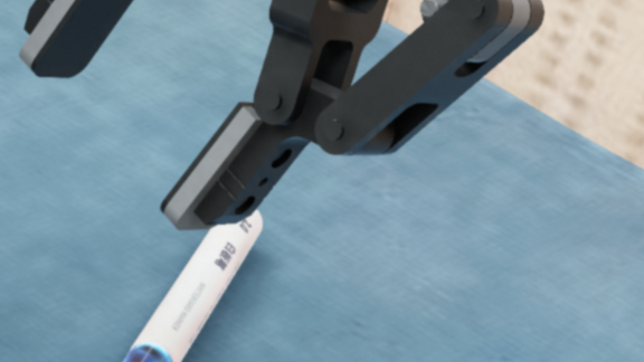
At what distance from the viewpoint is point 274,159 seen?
729 millimetres

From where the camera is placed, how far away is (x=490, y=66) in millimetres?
707

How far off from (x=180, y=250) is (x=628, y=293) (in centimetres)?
16.7

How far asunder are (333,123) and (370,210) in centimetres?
33.5

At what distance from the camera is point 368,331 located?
0.961 m

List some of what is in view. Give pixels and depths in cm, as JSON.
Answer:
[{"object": "white marker", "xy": [198, 286], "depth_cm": 92.6}]

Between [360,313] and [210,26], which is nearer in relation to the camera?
[360,313]

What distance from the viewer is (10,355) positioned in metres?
0.890

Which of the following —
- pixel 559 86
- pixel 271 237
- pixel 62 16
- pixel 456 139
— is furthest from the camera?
pixel 559 86

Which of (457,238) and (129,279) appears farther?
(457,238)

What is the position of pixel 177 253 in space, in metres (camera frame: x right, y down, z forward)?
(-0.048, 0.024, 0.974)

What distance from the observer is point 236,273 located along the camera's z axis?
972 millimetres

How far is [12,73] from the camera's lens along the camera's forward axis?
1.058 meters

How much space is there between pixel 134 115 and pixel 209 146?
0.333 m

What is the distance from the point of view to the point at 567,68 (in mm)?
1549

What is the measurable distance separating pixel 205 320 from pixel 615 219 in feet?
0.718

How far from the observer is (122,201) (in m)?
0.995

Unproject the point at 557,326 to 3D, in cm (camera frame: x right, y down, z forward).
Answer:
(8.1, 5.0, 99.8)
